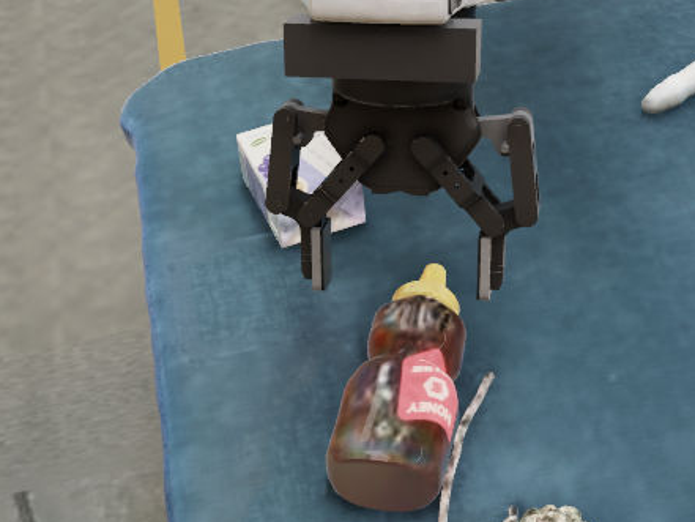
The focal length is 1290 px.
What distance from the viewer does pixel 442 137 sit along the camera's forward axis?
0.675 metres

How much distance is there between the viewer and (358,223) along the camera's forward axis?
886 mm

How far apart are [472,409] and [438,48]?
0.244 m

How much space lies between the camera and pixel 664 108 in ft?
3.105

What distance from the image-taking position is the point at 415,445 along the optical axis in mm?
681

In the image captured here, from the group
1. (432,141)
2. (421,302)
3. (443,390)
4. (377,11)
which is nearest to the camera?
(377,11)

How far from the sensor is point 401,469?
677 millimetres

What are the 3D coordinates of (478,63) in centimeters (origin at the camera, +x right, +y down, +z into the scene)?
(6.1, -9.2, 60.4)

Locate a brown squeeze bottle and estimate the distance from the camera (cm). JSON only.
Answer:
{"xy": [401, 374], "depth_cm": 71.6}

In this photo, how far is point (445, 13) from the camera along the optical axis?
580 millimetres

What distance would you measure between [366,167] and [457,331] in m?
0.126

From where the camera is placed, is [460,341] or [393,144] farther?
[460,341]

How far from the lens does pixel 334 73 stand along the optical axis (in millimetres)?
605

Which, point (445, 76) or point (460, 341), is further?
point (460, 341)

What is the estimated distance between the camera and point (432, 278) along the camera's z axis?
2.606 feet

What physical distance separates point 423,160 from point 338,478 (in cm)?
17.6

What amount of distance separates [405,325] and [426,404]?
6.0 cm

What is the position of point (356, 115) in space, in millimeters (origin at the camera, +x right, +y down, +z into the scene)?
(5, -76, 679)
